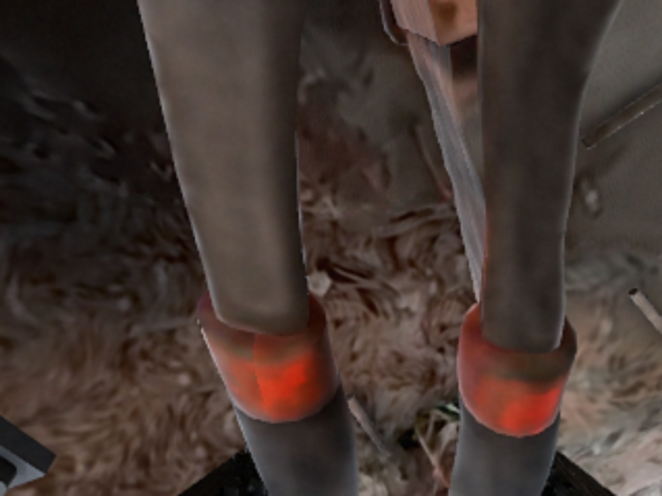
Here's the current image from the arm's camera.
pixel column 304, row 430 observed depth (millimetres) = 62
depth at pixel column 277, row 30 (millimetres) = 35
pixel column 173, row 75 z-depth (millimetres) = 39
